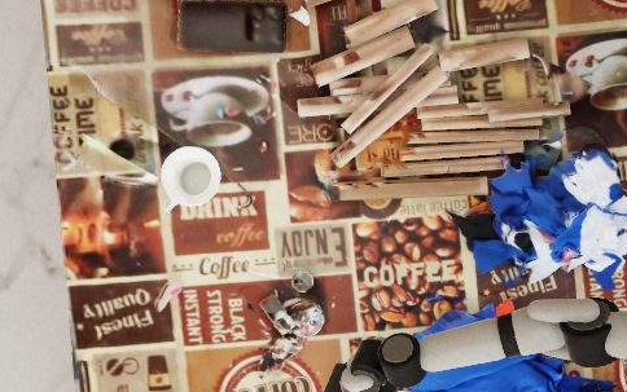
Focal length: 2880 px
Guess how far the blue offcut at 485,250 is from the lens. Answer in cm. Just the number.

450

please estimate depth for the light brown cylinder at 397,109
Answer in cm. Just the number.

448

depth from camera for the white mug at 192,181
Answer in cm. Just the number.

453

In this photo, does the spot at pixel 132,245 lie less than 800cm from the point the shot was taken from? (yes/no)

yes

